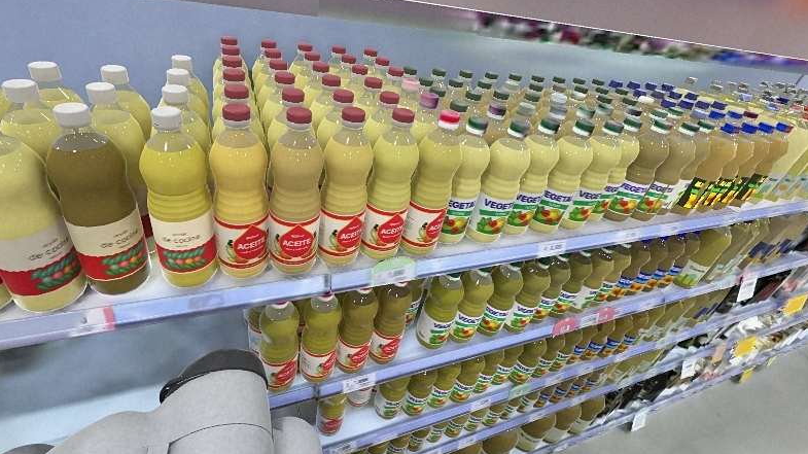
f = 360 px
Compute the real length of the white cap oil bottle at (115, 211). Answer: 26.3 cm
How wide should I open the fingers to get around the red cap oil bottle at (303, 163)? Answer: 6.8 cm
